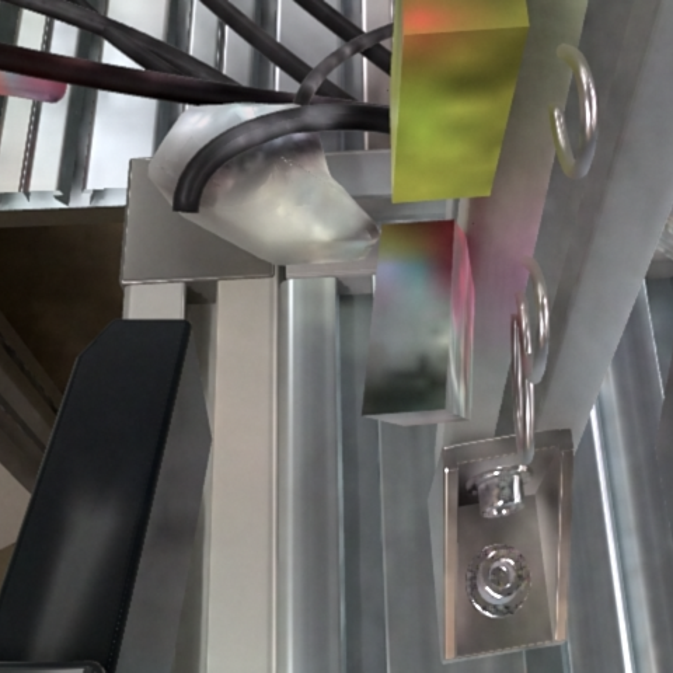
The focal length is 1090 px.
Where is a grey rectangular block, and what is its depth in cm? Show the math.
Position in the image: (418, 320)
Endpoints: (416, 424), (422, 221)
Span in the image = √((422 − 416)² + (424 − 221)²) = 203 px
True span ≈ 2.7 cm
Distance from the camera = focal length × true span / span in the image = 1090 × 2.7 / 203 = 14.5 cm
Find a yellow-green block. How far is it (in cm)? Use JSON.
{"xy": [442, 39], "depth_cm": 10.1}
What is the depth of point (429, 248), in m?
0.14
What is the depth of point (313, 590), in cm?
24.6
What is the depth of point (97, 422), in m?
0.09
